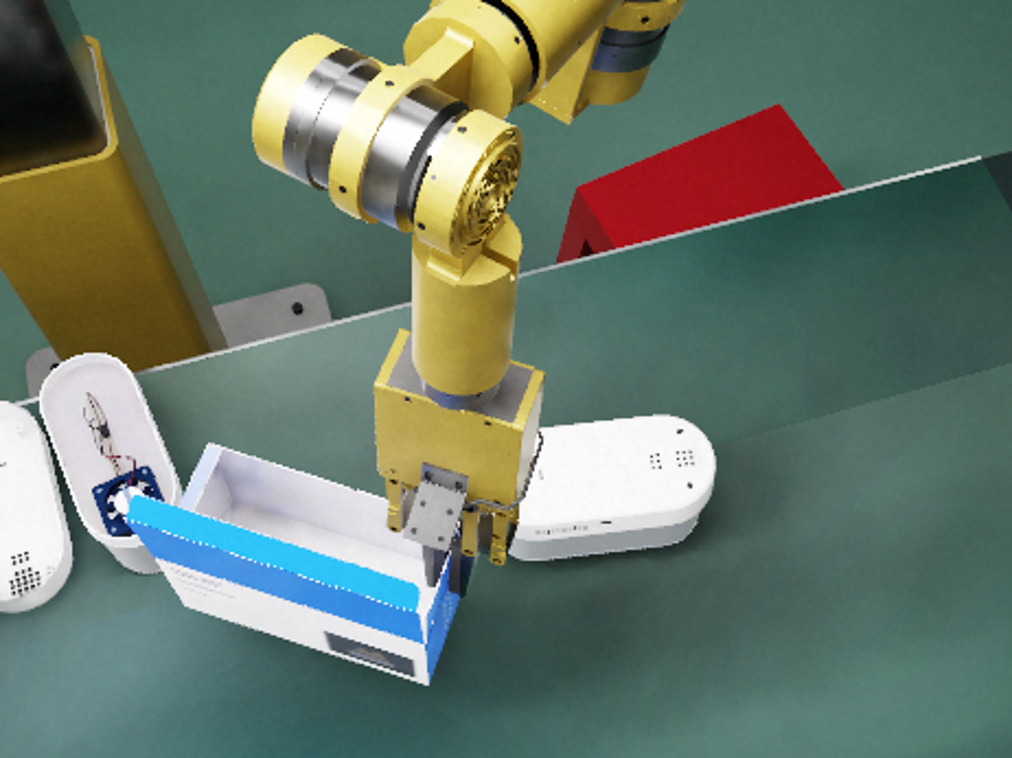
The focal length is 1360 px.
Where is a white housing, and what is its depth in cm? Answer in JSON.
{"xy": [132, 415], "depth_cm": 108.0}
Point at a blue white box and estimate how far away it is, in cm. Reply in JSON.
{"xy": [364, 610], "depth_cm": 83.6}
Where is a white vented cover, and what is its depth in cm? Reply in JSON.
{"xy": [9, 491], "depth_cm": 111.3}
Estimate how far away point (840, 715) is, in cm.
103.4
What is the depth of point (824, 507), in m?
1.12
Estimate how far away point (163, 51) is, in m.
2.33
